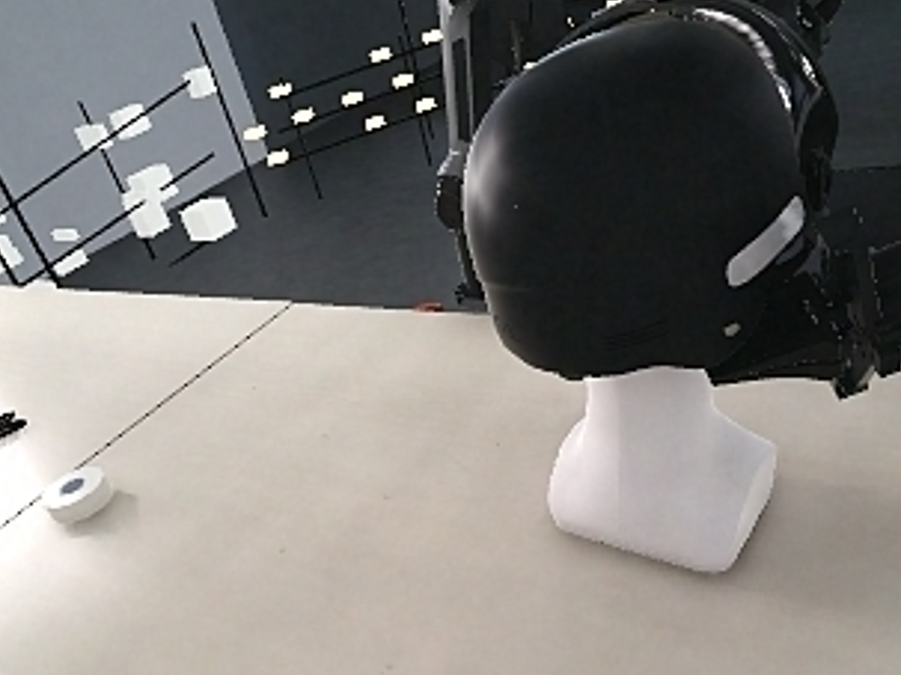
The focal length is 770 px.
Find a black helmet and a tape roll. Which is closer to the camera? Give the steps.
Black helmet: pixel (667, 108), depth: about 40.1 cm
Tape roll: pixel (72, 492), depth: about 90.7 cm
Compare the depths: 40.1 < 90.7
Answer: black helmet
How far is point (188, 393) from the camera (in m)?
1.071
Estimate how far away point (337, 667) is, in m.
0.610
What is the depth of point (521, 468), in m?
0.759
